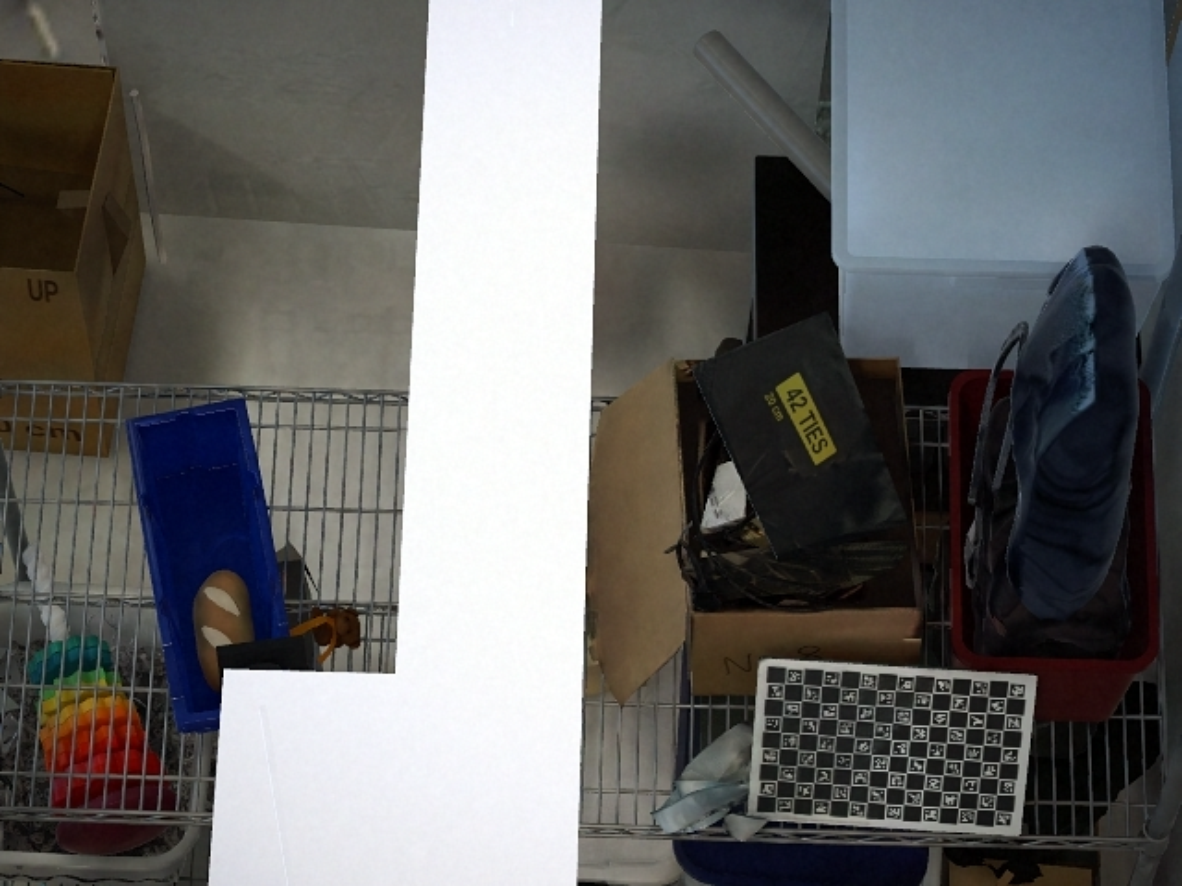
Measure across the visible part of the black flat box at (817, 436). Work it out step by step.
Real size ≈ 15.1 cm
Edge pixels: (737, 469), (867, 417)
Apparent size = √((867 − 737)² + (469 − 417)²) = 140 px
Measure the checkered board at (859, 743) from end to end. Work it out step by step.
Real size ≈ 29.7 cm
Edge pixels: (753, 737), (1028, 754)
Apparent size = √((1028 − 753)² + (754 − 737)²) = 276 px
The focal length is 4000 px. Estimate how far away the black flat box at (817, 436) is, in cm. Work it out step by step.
Distance = focal length × real size / apparent size = 4000 × 15.1 / 140 = 431.4 cm
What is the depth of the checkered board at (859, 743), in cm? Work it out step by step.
Distance = focal length × real size / apparent size = 4000 × 29.7 / 276 = 430.4 cm
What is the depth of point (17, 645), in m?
5.058
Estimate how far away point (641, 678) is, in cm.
437.0
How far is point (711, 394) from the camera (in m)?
4.347
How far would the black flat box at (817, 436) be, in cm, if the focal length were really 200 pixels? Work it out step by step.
Distance = focal length × real size / apparent size = 200 × 15.1 / 140 = 21.6 cm
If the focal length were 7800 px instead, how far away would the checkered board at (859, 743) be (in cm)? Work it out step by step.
Distance = focal length × real size / apparent size = 7800 × 29.7 / 276 = 839.3 cm
